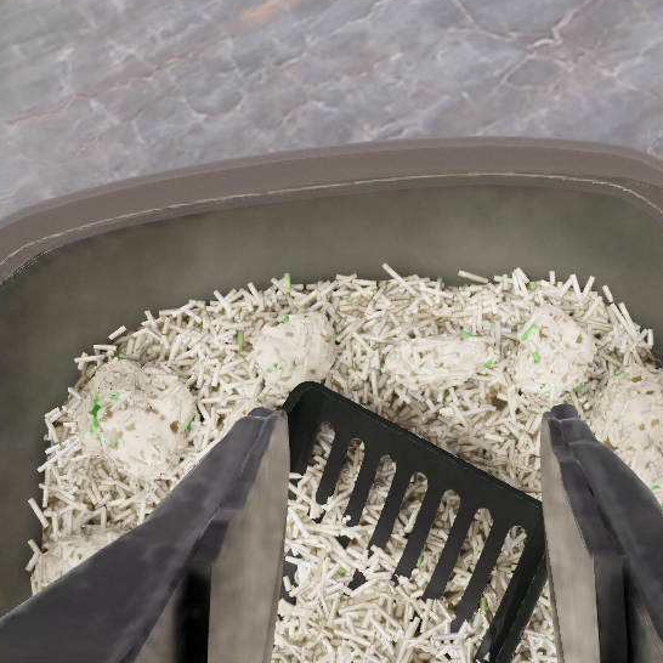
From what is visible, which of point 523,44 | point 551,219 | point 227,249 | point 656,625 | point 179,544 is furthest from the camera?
point 523,44

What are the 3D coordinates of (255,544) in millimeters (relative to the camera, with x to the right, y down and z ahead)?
(-8, 24, 118)

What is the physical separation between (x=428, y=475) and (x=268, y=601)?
0.185 metres

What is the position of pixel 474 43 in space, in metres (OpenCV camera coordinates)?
(0.060, -0.121, 0.424)

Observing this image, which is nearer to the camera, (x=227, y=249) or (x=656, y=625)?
(x=656, y=625)

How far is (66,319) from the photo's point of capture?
14.04 inches

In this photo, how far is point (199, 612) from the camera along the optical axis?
9.4 centimetres

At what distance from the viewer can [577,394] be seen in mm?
341

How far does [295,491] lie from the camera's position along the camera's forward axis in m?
0.337

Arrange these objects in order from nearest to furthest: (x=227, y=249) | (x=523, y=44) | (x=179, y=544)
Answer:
(x=179, y=544)
(x=227, y=249)
(x=523, y=44)

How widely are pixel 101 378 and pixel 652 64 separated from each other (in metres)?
0.246

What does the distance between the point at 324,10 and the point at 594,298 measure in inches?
7.40

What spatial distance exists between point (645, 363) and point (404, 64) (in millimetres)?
166

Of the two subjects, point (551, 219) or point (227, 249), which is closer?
point (551, 219)

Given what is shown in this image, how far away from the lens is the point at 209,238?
1.134ft

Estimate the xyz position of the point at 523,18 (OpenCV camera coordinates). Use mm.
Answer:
(81, -132, 424)

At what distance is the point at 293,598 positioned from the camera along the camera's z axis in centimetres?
33.4

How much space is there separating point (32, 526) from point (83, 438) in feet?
0.128

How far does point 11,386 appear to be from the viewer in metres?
0.351

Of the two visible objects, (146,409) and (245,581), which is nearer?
(245,581)

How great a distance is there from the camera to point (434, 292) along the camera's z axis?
0.350 meters

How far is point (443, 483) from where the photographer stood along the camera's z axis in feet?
1.017
